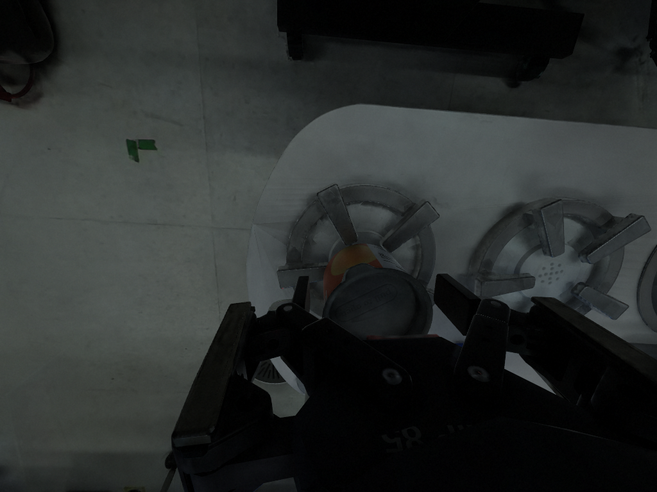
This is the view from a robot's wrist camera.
<question>Work out whether the surface at (654,182) or the surface at (240,357) is the more distant one.</question>
<answer>The surface at (654,182)</answer>
<question>depth of the surface at (489,227) relative to the surface at (353,292), how much more
Roughly is fine.</question>
<answer>6cm</answer>
<question>Which of these two is further from the camera: the surface at (378,387), the surface at (609,266)?</question>
<answer>The surface at (609,266)</answer>
<question>What depth would a depth sensor at the camera report for the surface at (629,187)? Roughly is fine.</question>
<answer>20cm</answer>
<question>Could you work out the distance between the surface at (654,182) and the surface at (489,227)? Roughly is fine.</question>
<answer>14cm</answer>
